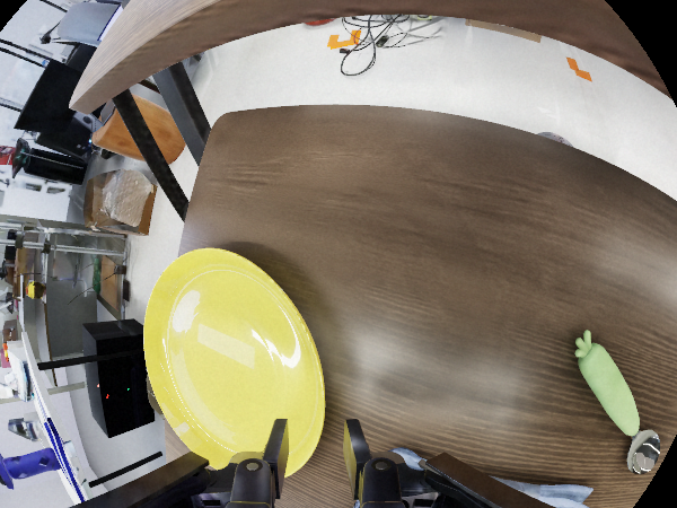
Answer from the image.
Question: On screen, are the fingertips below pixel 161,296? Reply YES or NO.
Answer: YES.

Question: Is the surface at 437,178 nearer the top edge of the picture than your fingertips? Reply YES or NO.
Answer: YES.

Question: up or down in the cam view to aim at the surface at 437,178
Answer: Up.

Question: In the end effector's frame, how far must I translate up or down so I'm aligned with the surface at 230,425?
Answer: Down: 1.6 inches.

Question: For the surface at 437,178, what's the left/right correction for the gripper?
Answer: Right: 2.7 inches.

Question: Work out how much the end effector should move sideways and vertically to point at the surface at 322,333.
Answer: Right: 0.1 inches, then up: 1.7 inches.

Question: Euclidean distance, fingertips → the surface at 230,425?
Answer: Around 4.3 inches.

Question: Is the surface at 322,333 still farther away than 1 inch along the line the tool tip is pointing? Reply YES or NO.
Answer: YES.

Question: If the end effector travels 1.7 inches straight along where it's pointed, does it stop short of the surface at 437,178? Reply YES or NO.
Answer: NO.

